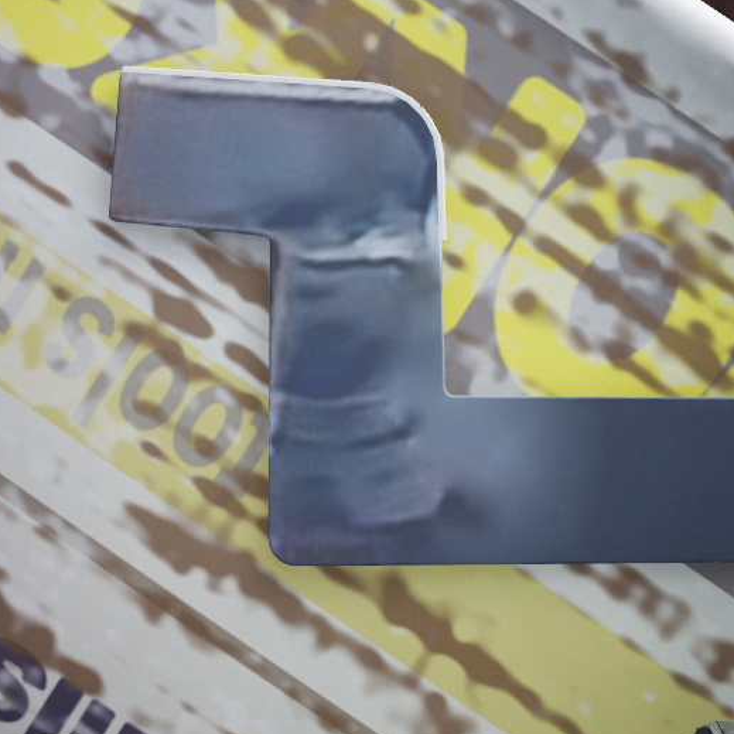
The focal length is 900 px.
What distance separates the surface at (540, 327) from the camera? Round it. From the viewpoint of this photo, the surface at (540, 327) is 0.19 metres away.
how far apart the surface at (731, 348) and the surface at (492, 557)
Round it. Taking depth into account, the surface at (731, 348) and the surface at (492, 557) are 0.07 metres apart.
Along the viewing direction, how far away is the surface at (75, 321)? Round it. The surface at (75, 321) lies at roughly 0.20 metres from the camera.
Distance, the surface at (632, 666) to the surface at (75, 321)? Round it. The estimated distance from the surface at (75, 321) to the surface at (632, 666) is 0.14 metres.
